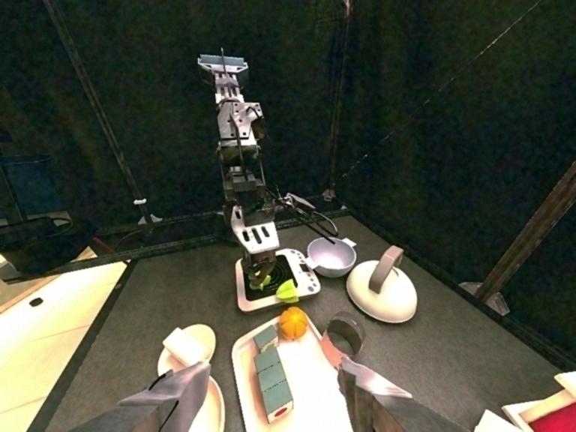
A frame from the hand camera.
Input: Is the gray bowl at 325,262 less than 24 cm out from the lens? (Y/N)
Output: N.
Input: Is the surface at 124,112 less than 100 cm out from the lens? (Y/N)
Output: Y.
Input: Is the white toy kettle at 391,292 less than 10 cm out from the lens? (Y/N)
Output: N.
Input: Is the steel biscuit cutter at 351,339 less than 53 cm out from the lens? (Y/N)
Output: Y.
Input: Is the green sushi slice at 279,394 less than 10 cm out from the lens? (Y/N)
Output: N.
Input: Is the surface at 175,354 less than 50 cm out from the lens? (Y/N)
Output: Y.
